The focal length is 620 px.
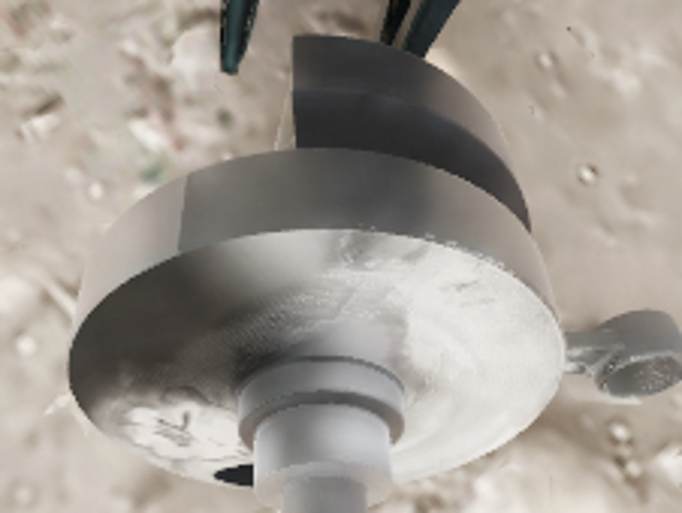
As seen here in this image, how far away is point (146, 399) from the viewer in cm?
12.0

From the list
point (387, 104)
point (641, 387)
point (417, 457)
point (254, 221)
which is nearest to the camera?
point (254, 221)

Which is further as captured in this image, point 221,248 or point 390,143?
point 390,143

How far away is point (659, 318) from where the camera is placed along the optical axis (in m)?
0.16

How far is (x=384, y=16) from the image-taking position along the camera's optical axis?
0.20 m

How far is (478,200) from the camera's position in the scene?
104 millimetres

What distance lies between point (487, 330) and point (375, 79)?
4.7 cm

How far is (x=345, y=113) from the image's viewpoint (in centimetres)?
11.4

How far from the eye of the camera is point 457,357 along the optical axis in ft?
0.37

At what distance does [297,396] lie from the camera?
0.353 ft

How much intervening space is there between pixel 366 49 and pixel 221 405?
0.07 m

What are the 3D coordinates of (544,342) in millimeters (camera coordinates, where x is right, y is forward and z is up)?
(37, 111, -16)

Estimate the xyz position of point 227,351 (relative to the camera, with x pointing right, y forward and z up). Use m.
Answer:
(-0.020, 0.109, -0.017)

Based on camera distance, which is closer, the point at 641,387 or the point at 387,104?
the point at 387,104

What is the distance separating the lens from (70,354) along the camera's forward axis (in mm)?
108

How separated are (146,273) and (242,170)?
0.070 ft

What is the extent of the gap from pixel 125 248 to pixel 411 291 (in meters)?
0.04
